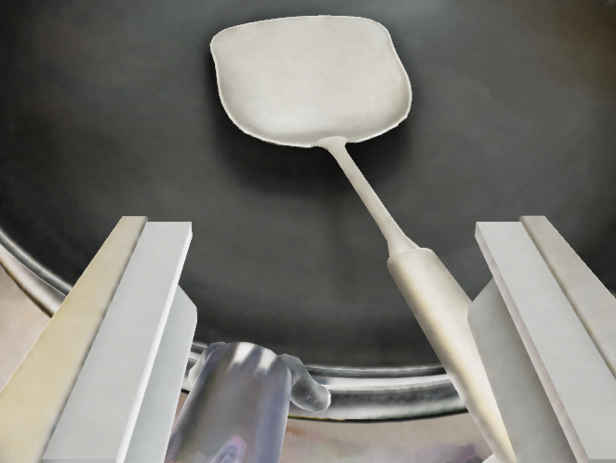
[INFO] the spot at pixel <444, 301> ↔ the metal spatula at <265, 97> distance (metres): 0.202
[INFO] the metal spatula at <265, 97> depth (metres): 0.425
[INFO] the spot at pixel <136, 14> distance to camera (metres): 0.434
